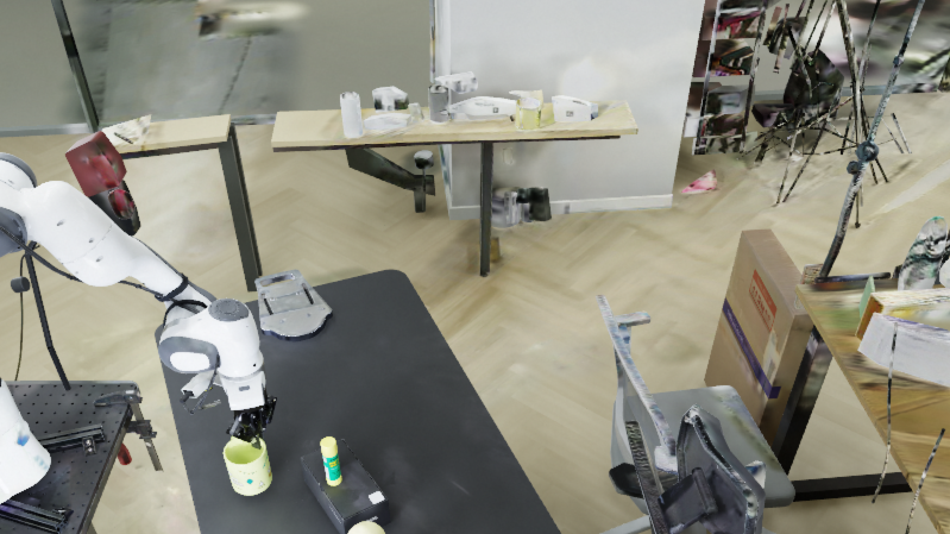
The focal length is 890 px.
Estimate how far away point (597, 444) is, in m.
3.010
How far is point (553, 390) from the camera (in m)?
3.201
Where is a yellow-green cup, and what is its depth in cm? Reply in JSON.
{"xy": [256, 472], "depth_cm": 182.2}
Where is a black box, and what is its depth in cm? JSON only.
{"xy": [371, 514], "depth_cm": 178.9}
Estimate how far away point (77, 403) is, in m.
2.059
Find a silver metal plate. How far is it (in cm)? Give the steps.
Position in the image: (295, 306)
Endpoints: (259, 312), (323, 300)
Span in pixels = √((323 - 259)² + (312 - 300)²) = 65 px
Physical span ≈ 16.9 cm
Distance = focal length · physical span / span in pixels = 890 · 16.9 / 65 = 231.4 cm
